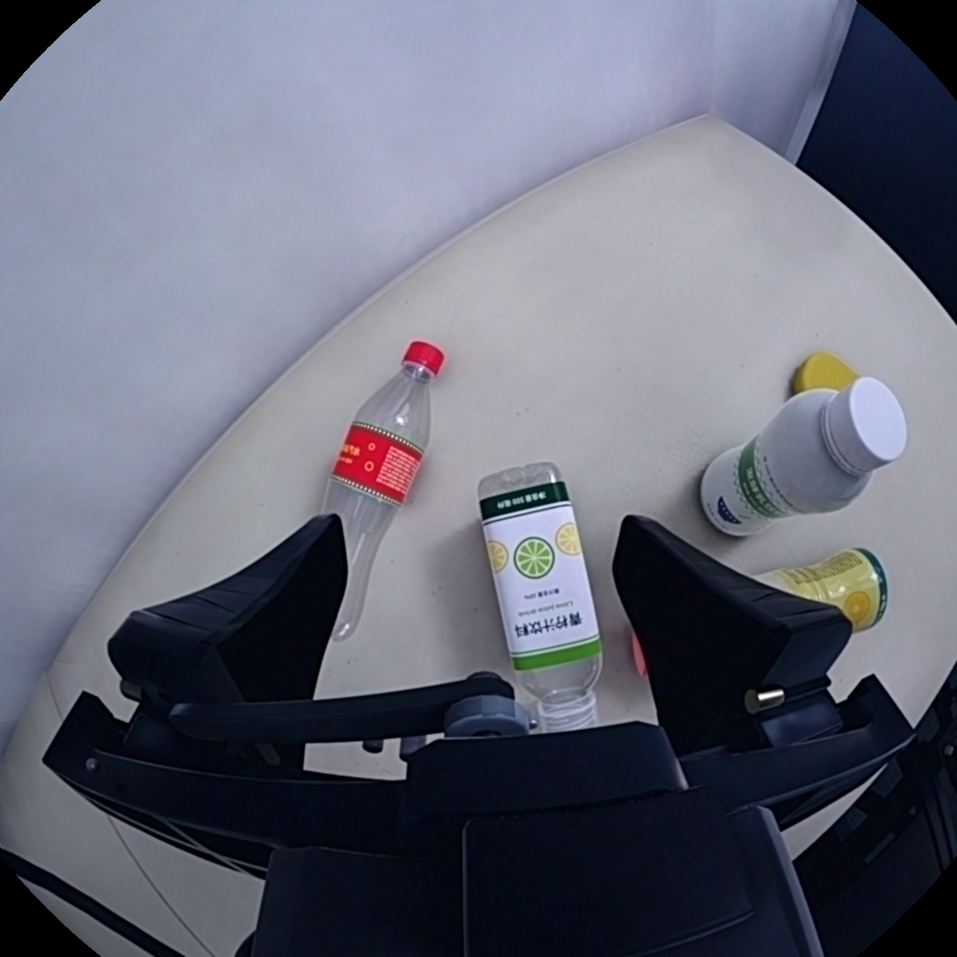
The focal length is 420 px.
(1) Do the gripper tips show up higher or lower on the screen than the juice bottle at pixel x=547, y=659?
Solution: In the shot, the gripper tips appear higher than the juice bottle at pixel x=547, y=659.
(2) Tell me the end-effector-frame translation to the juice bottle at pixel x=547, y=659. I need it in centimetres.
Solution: To bring the fingertips to the juice bottle at pixel x=547, y=659, the gripper must move 4.1cm right, 12.6cm down and 5.9cm forward.
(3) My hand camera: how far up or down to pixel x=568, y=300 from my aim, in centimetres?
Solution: To bring the jaws onto pixel x=568, y=300 vertically in the wrist view, the gripper should travel 6.2cm up.
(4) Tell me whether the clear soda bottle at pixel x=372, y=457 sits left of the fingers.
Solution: yes
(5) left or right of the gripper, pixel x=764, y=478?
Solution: With the gripper as reference, pixel x=764, y=478 sits to the right.
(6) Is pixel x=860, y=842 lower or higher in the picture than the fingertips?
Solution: In the picture, pixel x=860, y=842 appears lower than the fingertips.
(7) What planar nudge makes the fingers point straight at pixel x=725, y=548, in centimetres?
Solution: To center pixel x=725, y=548 on the tool axis, the gripper moves 18.9cm right and 9.9cm down.
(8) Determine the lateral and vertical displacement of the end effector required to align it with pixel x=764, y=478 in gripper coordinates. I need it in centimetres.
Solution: Aligning the claw with pixel x=764, y=478 in the tool frame takes 15.2cm right and 1.2cm down.
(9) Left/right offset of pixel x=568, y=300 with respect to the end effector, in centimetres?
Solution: The left-right offset of pixel x=568, y=300 with respect to the end effector is 8.8cm right.
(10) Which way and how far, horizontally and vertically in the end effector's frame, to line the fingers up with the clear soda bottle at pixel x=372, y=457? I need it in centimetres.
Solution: The alignment correction needed for the clear soda bottle at pixel x=372, y=457 in the gripper frame is 6.7cm left and 3.8cm down.
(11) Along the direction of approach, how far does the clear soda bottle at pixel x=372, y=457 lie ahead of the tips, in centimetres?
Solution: Projected onto the approach axis, the distance from the fingertips to the clear soda bottle at pixel x=372, y=457 comes to 15.7cm.
